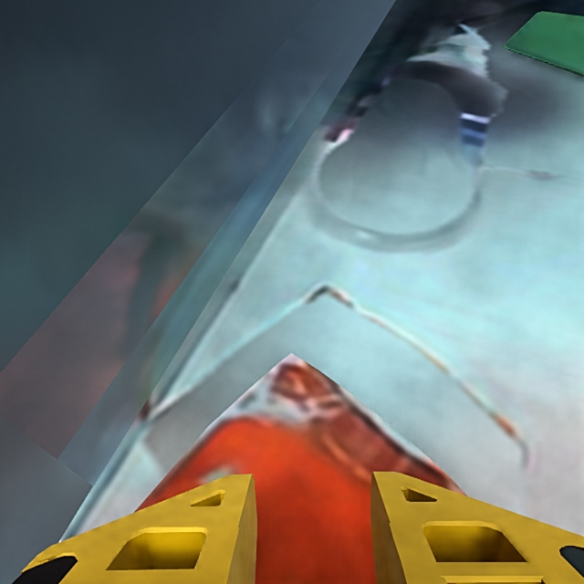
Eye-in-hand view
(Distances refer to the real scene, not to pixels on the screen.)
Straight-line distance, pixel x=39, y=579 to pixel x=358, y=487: 8 centimeters.
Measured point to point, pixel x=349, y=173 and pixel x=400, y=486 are 14 centimeters apart.
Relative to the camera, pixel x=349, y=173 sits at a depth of 19 centimeters.
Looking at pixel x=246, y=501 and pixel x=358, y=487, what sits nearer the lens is pixel x=246, y=501.
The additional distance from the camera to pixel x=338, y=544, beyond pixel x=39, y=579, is 5 centimeters.
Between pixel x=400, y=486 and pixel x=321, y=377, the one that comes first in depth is pixel x=400, y=486.
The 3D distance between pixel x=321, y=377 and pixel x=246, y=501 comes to 6 centimeters.
